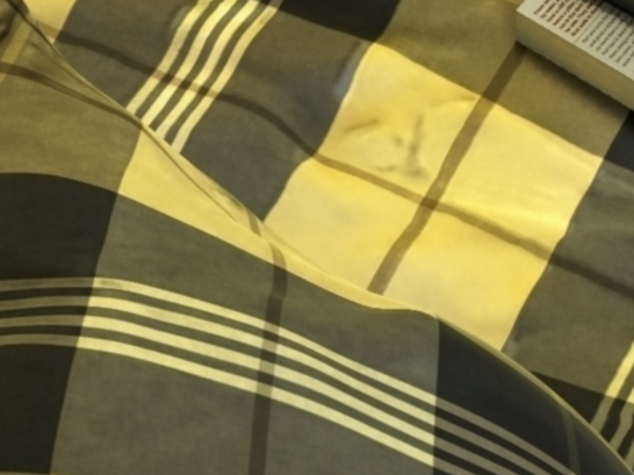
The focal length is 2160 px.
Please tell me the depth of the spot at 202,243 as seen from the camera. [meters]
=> 0.905
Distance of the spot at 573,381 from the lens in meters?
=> 1.118
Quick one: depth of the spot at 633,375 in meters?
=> 1.123
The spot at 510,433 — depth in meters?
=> 0.904
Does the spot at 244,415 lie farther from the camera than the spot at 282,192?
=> No
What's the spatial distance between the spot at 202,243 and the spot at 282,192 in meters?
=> 0.262
